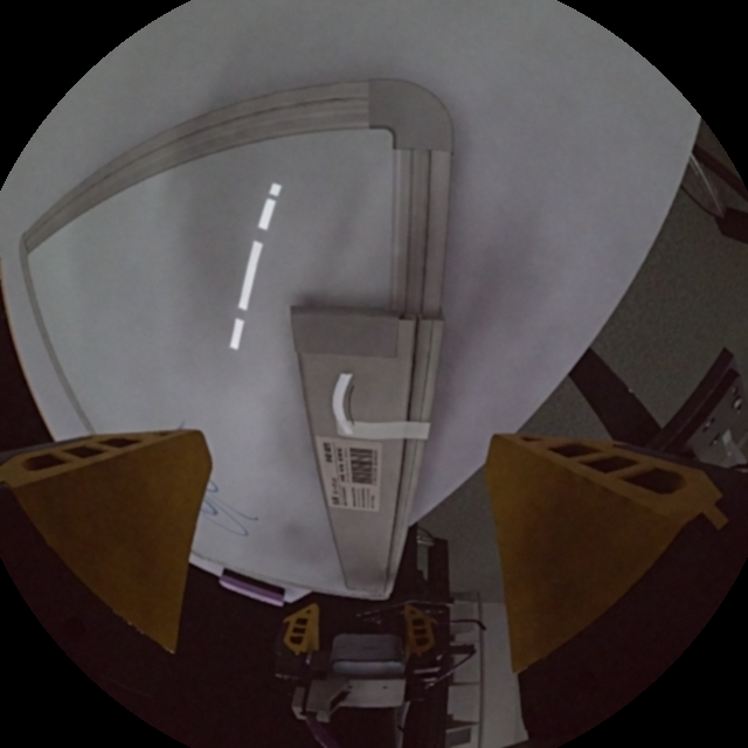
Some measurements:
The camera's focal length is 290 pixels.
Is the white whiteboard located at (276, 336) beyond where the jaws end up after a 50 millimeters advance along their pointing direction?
no

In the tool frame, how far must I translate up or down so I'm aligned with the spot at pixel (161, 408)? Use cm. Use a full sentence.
In the end effector's frame, the vertical correction needed to align with the spot at pixel (161, 408) is 2.2 centimeters down.

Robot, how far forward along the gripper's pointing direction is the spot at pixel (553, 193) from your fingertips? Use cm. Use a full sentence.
Projected onto the approach axis, the distance from the fingertips to the spot at pixel (553, 193) comes to 2.9 centimeters.

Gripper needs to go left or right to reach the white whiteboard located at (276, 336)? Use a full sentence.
With the gripper as reference, the white whiteboard located at (276, 336) sits to the left.

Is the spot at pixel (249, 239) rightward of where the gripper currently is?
no

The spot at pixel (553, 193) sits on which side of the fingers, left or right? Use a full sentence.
To line up with the spot at pixel (553, 193), the gripper must shift right.

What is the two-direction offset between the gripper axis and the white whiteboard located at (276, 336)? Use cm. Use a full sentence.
In the tool frame, pointing the fingers straight at the white whiteboard located at (276, 336) calls for a shift of 2.8 centimeters left and 2.3 centimeters up.

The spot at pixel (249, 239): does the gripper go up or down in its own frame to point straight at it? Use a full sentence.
For pointing at the spot at pixel (249, 239), the required vertical shift in gripper coordinates is up.

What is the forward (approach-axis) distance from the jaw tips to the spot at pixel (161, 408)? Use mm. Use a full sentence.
Ignoring sideways offset, the spot at pixel (161, 408) is ahead of the fingertips along the approach axis by 56 millimeters.

